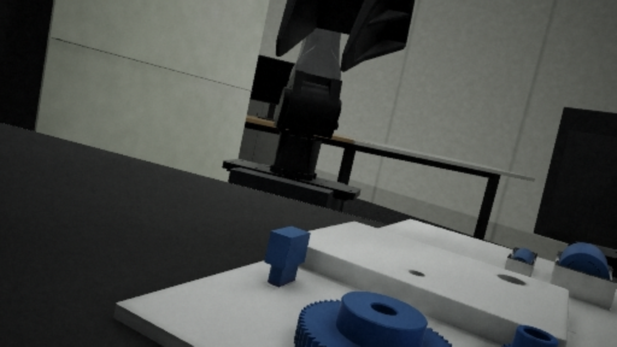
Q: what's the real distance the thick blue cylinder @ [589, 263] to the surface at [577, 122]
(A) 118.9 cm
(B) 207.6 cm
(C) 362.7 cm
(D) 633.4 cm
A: (A) 118.9 cm
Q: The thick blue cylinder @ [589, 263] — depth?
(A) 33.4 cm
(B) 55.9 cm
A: (A) 33.4 cm
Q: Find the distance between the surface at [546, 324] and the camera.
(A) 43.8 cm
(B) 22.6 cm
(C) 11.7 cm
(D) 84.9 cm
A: (B) 22.6 cm
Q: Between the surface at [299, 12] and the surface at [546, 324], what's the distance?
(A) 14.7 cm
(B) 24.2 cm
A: (B) 24.2 cm
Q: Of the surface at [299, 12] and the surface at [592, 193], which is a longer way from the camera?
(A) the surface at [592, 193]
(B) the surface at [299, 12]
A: (A) the surface at [592, 193]
